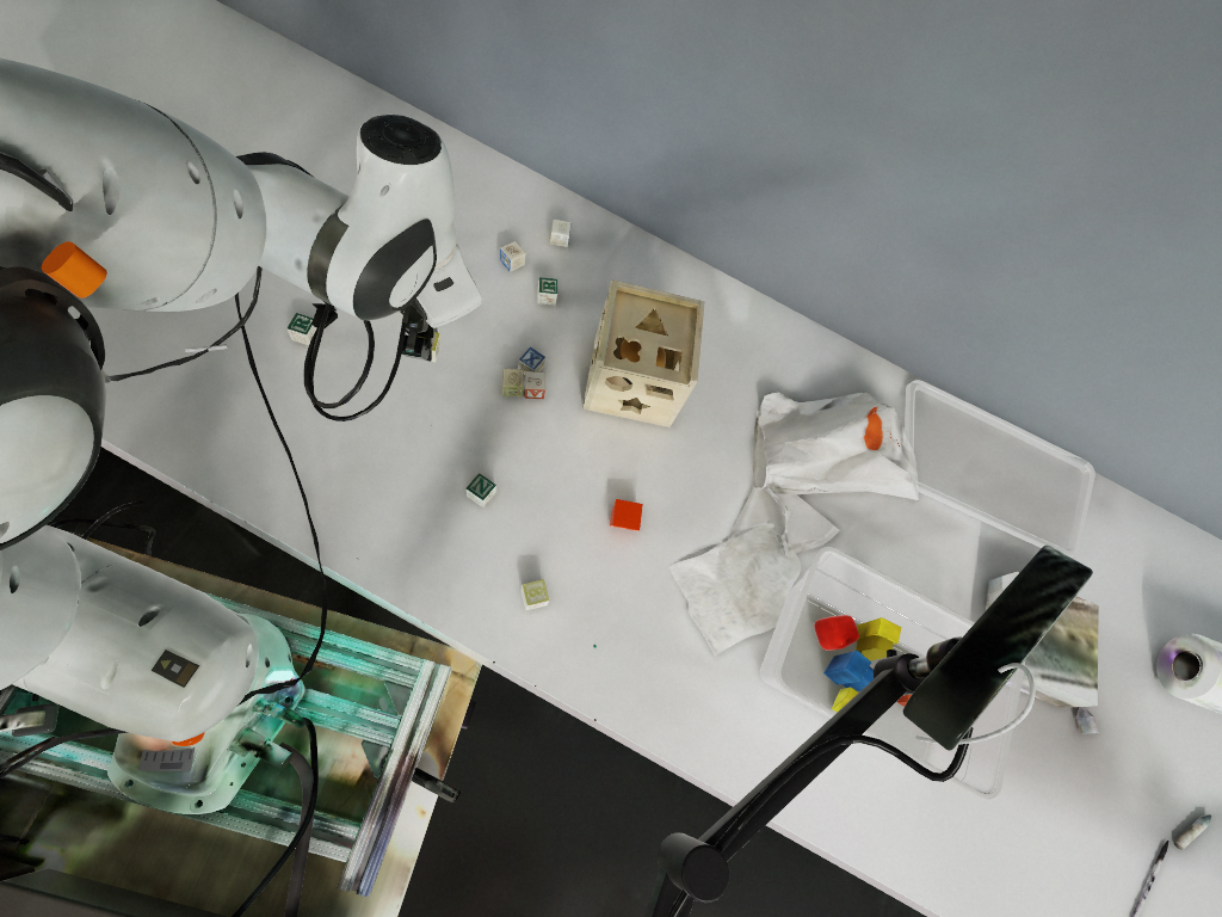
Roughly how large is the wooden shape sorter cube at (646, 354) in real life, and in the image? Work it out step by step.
Physical size ≈ 19.5 cm
Opposite edges: (633, 420), (660, 291)
Apparent size = √((660 - 633)² + (420 - 291)²) = 132 px
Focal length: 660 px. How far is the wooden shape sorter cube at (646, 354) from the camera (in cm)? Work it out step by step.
Distance from the camera = focal length · physical size / apparent size = 660 · 19.5 / 132 = 97.5 cm
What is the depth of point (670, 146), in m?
1.014
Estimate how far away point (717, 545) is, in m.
0.965
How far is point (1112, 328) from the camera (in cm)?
92.2
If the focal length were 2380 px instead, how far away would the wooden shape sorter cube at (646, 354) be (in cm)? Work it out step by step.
Distance from the camera = focal length · physical size / apparent size = 2380 · 19.5 / 132 = 351.6 cm
